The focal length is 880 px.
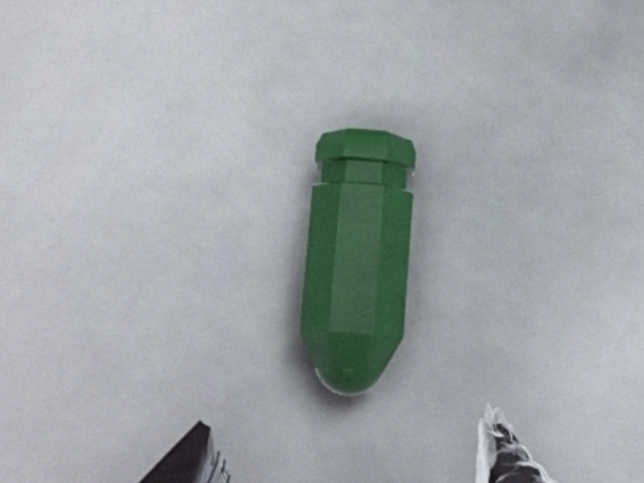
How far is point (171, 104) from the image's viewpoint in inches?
6.49

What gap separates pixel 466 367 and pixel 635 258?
1.47 inches

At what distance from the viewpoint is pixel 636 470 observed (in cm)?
15.2

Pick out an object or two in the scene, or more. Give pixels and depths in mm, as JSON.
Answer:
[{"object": "crayon", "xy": [350, 315], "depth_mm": 141}]

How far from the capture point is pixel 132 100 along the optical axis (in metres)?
0.165

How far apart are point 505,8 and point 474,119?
23 millimetres

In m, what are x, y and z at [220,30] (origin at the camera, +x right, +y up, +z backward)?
(-0.019, 0.039, -0.166)

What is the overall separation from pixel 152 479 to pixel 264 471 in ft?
0.192

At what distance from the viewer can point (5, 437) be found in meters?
0.160

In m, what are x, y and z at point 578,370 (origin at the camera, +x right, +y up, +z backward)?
(0.046, -0.023, -0.154)

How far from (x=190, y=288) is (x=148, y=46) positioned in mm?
46

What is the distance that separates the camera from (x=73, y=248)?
16.3cm

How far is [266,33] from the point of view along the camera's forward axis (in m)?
0.166

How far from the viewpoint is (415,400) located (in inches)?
6.13

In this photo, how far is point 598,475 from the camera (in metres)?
0.152
